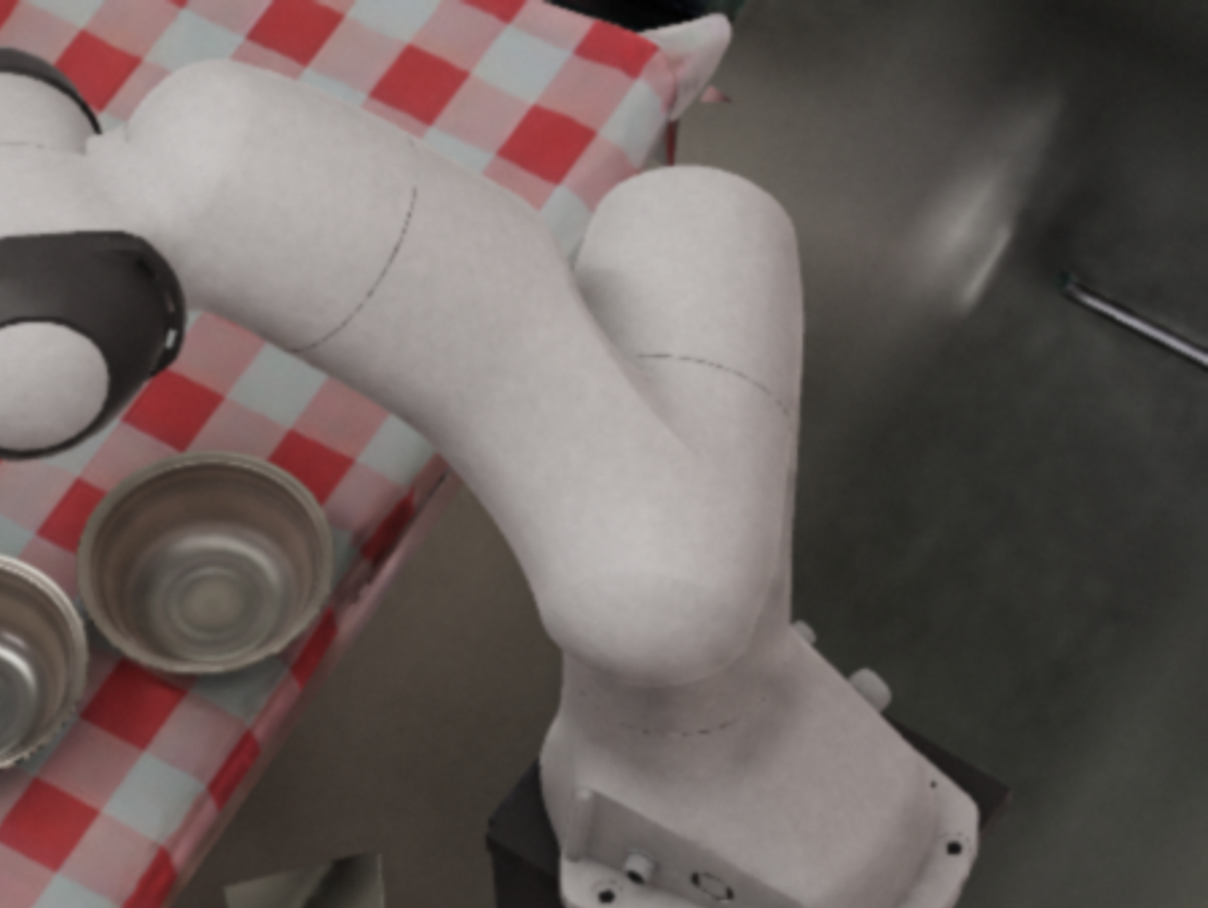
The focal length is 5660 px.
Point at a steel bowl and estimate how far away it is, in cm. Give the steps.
Pixel: (197, 581)
Opposite edges: (75, 562), (335, 562)
Size in pixels = 335 − 75 = 260 px
Physical size ≈ 13.4 cm
Distance from the camera = focal length × physical size ÷ size in pixels = 5660 × 13.4 ÷ 260 = 291.7 cm
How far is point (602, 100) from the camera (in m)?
3.087
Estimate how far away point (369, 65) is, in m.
3.110
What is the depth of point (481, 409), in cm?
247.7
